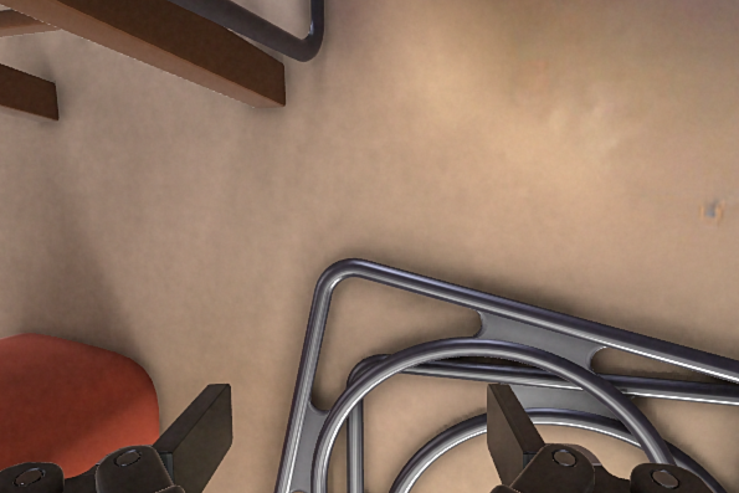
Q: fingertip offset to the point at (160, 138) in gripper frame?
Answer: 0.175 m left; 0.113 m up; 0.199 m forward
Do I correct left or right to get aligned with the point at (411, 477)?
Answer: right
Is the point at (107, 272) right of the gripper or left of it?
Answer: left
The point at (411, 477) — how far ahead of the fingertips along the approach axis?
Answer: about 0.158 m
How far above or below the gripper's pointing line does the point at (411, 477) sit in the in-hand camera?
Answer: 0.147 m down
How far forward must the end effector still travel before its fingertips draw even with the point at (107, 272)?
Answer: about 0.214 m
